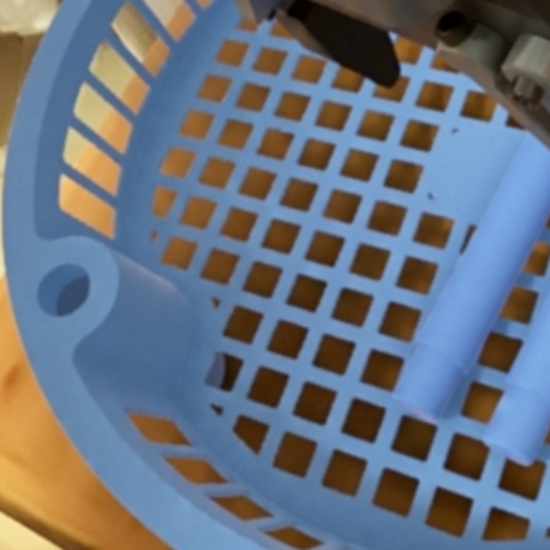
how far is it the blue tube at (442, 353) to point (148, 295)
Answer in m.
0.104 meters.
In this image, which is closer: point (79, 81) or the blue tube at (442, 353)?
The blue tube at (442, 353).
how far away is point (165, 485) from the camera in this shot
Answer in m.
0.255 meters.
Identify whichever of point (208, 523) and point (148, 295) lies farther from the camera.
Point (148, 295).
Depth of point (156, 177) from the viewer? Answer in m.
0.367 meters.
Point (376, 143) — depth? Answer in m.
0.344 meters.
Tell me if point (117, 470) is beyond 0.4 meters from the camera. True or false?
False.
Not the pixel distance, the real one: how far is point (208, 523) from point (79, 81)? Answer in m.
0.181 meters.
